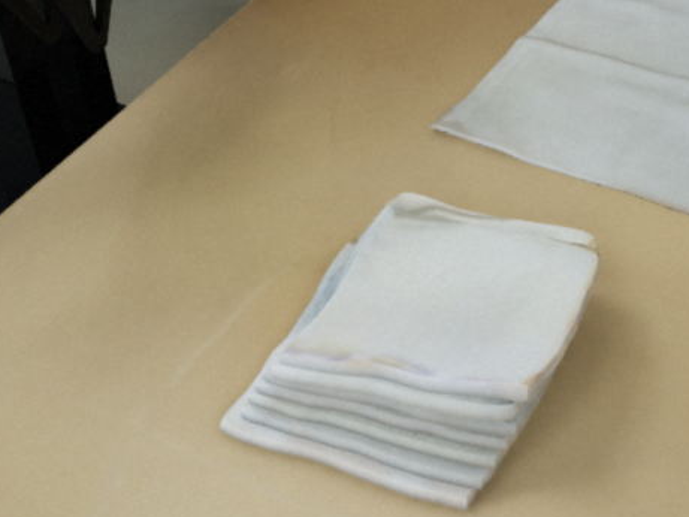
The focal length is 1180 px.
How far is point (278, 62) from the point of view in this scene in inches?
40.61

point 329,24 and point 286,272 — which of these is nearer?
point 286,272

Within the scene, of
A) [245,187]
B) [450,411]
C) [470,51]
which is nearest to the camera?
[450,411]

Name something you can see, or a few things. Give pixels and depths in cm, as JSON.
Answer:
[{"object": "folded towel", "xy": [493, 299], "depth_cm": 70.4}]

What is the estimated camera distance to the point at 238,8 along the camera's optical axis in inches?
97.61

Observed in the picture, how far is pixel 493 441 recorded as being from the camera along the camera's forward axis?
2.198ft

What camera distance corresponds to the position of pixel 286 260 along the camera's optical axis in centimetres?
85.1

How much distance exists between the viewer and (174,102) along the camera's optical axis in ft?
3.272

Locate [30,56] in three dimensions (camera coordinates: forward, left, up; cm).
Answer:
(129.9, 34.7, 22.4)

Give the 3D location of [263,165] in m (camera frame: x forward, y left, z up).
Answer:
(0.930, 0.064, 0.074)

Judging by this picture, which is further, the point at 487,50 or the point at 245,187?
the point at 487,50

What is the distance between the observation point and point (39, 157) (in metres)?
1.364

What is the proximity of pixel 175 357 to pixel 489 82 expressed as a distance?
1.229 feet

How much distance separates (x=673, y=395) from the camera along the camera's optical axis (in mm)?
745

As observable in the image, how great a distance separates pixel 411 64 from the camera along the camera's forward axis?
101.7cm

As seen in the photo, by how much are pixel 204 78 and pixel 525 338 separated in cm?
46.2

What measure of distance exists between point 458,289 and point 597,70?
0.352m

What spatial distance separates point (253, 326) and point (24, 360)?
0.514 feet
